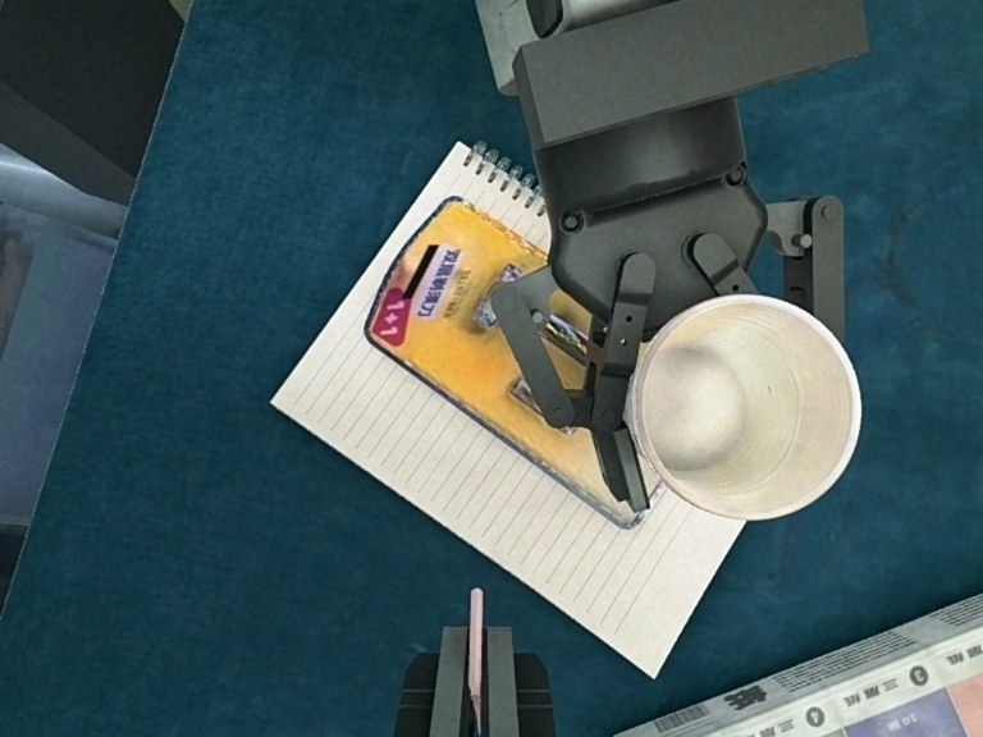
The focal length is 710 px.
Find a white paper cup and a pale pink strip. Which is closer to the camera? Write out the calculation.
White paper cup: at (757, 439), depth: about 28.4 cm
Pale pink strip: at (475, 696), depth: about 14.1 cm
Comparison: 14.1 < 28.4
Closer to the camera: pale pink strip
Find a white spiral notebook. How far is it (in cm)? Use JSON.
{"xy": [387, 425], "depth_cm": 38.6}
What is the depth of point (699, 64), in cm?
18.7
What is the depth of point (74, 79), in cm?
50.2
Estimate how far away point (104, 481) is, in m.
0.394
